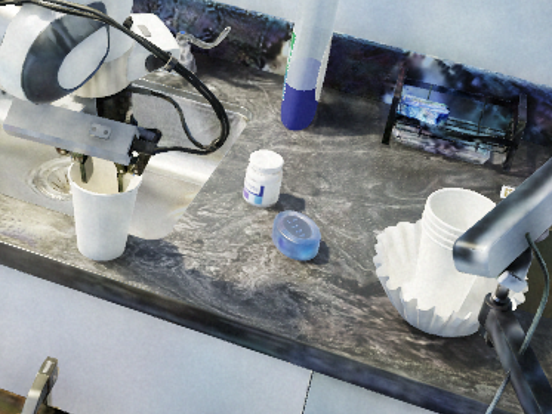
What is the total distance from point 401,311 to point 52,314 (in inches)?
17.12

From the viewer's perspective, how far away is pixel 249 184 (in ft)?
4.152

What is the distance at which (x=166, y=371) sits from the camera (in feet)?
3.875

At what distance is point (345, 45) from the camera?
154.1cm

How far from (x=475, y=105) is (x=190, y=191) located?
18.74 inches

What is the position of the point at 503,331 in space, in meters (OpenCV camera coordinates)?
(0.191, 0.105, 0.817)

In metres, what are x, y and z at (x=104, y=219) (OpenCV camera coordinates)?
(-0.199, 0.015, 1.094)

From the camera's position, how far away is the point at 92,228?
110.4 cm

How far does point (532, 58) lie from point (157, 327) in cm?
73.5

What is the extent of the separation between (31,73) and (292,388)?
516mm

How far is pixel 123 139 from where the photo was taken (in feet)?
3.001

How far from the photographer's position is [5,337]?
124.2 cm

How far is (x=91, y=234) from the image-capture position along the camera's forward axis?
3.646ft

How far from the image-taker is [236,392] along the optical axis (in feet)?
3.813
